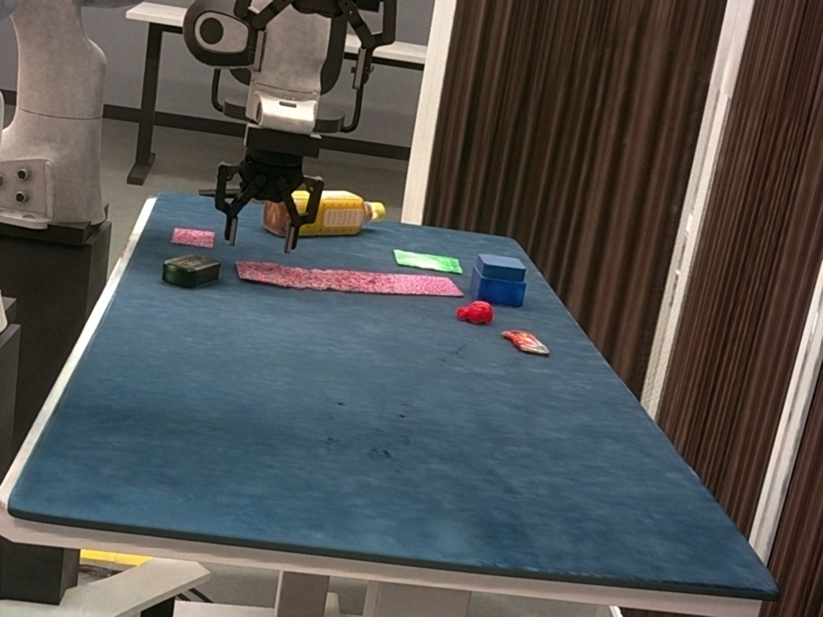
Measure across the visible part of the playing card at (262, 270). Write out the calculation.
True size ≈ 5.6 cm
Edges: (238, 268), (281, 273)
Size in the image = √((281 - 238)² + (273 - 268)²) = 43 px
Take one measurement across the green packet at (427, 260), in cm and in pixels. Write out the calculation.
True size ≈ 9.4 cm
Edges: (395, 256), (458, 265)
Size in the image = √((458 - 395)² + (265 - 256)²) = 64 px
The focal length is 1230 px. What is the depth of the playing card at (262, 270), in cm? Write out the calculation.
Distance from the camera = focal length × true size / size in the image = 1230 × 5.6 / 43 = 160.2 cm
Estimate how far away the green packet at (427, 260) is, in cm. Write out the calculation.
Distance from the camera = focal length × true size / size in the image = 1230 × 9.4 / 64 = 180.7 cm
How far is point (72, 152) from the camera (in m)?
1.600
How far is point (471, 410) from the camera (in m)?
1.234
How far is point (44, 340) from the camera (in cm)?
164.7
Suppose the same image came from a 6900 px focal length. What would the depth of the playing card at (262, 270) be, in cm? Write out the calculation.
Distance from the camera = focal length × true size / size in the image = 6900 × 5.6 / 43 = 898.6 cm
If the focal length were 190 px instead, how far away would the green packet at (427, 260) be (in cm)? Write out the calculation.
Distance from the camera = focal length × true size / size in the image = 190 × 9.4 / 64 = 27.9 cm
